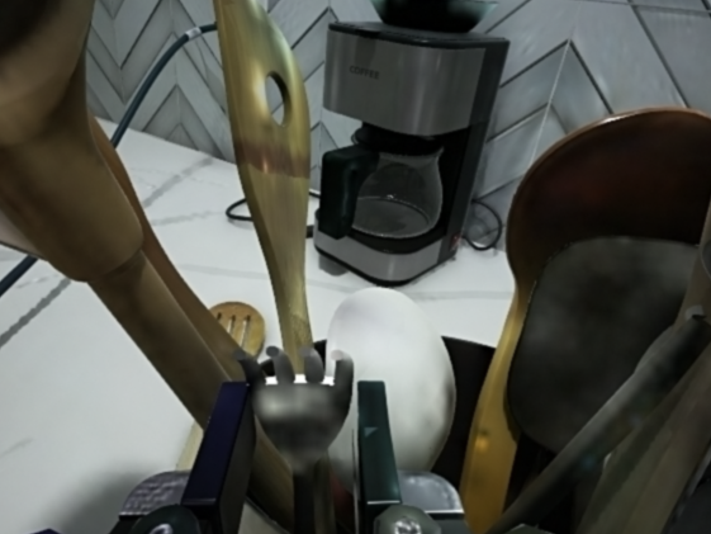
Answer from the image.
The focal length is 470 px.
measured depth of point (200, 121): 80.8 cm
the light wooden spoon at (260, 143) camera distance: 17.7 cm
point (205, 513) camera depth: 8.8 cm
